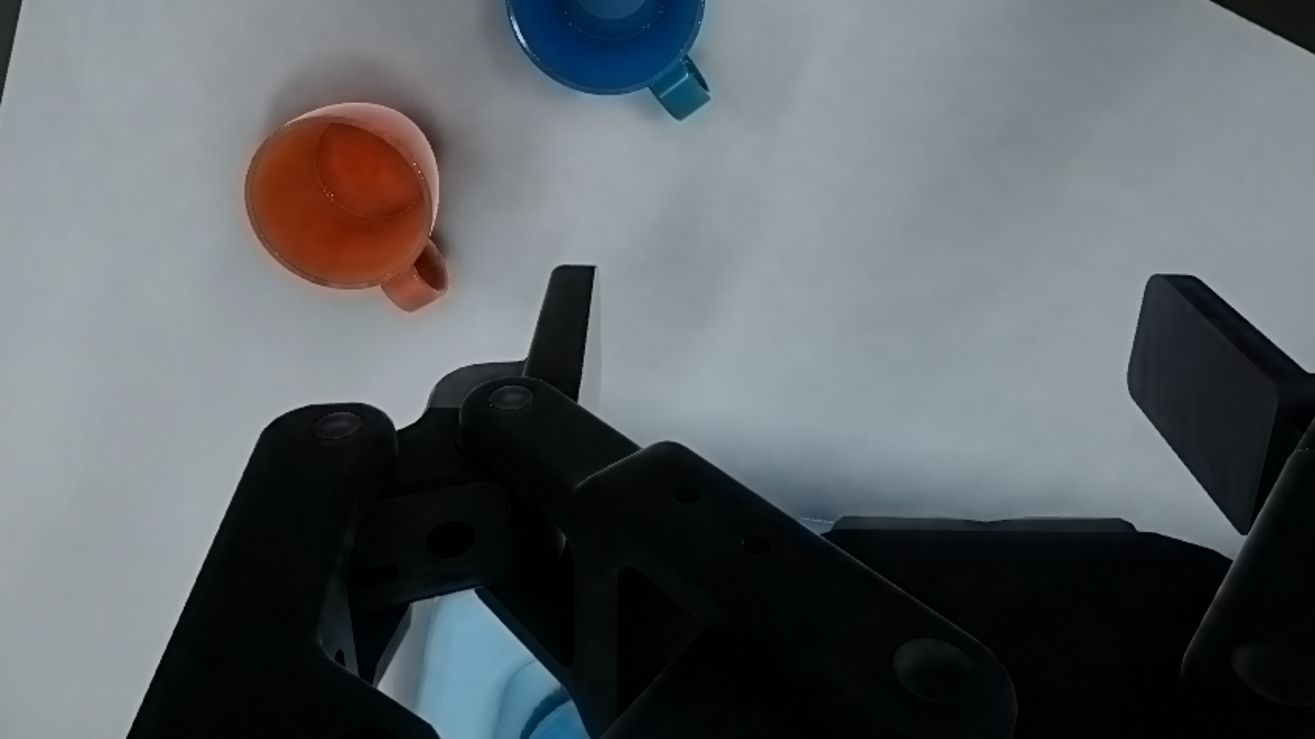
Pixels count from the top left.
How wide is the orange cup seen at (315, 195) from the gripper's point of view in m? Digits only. 0.060
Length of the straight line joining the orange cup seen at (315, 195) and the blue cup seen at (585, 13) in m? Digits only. 0.114
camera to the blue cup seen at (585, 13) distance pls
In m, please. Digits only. 0.338
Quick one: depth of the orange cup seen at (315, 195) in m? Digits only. 0.356
